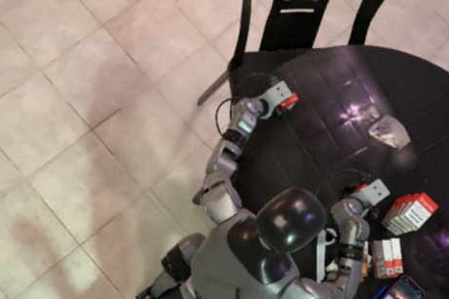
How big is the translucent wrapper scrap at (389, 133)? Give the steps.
Physical span ≈ 10.0 cm
Opposite edges: (379, 121), (400, 148)
Span in pixels = sqrt((400 - 379)^2 + (148 - 121)^2) = 34 px
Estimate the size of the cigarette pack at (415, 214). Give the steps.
Physical span ≈ 9.5 cm
Opposite edges: (407, 224), (430, 199)
Span in pixels = sqrt((430 - 407)^2 + (224 - 199)^2) = 34 px
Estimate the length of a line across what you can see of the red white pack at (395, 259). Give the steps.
Physical span ≈ 9.6 cm
Opposite edges: (394, 238), (396, 274)
Span in pixels = sqrt((396 - 394)^2 + (274 - 238)^2) = 36 px
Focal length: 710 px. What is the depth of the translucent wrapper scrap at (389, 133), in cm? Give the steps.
Distance from the camera = focal length * physical span / span in pixels = 710 * 10.0 / 34 = 208.8 cm
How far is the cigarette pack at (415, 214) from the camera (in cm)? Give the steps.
Distance from the camera = focal length * physical span / span in pixels = 710 * 9.5 / 34 = 198.4 cm
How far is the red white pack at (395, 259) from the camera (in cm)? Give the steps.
Distance from the camera = focal length * physical span / span in pixels = 710 * 9.6 / 36 = 189.3 cm
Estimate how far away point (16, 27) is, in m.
2.854
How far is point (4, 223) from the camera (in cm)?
258.1
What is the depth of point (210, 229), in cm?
269.3
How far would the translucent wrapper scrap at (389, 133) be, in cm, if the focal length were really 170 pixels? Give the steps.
Distance from the camera = focal length * physical span / span in pixels = 170 * 10.0 / 34 = 50.0 cm
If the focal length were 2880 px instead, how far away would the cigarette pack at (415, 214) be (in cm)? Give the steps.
Distance from the camera = focal length * physical span / span in pixels = 2880 * 9.5 / 34 = 804.7 cm
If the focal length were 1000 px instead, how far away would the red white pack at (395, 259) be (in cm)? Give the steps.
Distance from the camera = focal length * physical span / span in pixels = 1000 * 9.6 / 36 = 266.7 cm
